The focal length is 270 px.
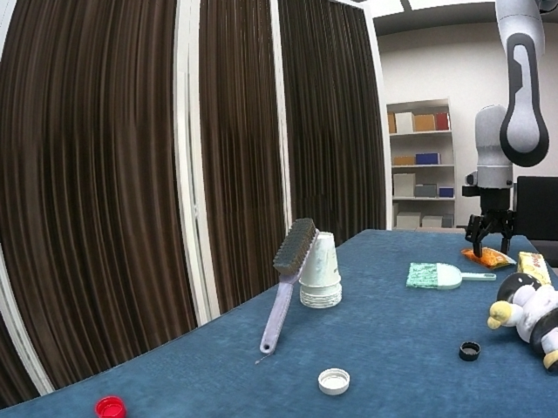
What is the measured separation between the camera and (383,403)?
0.202 meters

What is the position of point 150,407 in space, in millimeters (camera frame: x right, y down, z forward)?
(-134, 207, 205)

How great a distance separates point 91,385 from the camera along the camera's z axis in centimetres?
22.1

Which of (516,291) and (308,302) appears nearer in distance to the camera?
(516,291)

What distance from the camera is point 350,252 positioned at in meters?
0.701

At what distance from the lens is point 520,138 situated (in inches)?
12.33

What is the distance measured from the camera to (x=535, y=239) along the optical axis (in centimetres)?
85.2

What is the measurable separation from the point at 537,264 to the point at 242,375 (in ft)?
1.699

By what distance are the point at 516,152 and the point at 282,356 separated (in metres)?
0.490

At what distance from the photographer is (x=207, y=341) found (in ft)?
1.114

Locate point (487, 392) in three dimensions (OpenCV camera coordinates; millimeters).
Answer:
(211, 186, 170)

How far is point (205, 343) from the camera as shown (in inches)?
13.19

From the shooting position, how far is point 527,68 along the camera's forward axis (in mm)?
283

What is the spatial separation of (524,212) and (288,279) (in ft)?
4.039

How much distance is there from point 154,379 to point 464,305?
0.457 meters

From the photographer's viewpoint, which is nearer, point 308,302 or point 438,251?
point 308,302

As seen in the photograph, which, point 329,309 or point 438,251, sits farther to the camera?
point 438,251
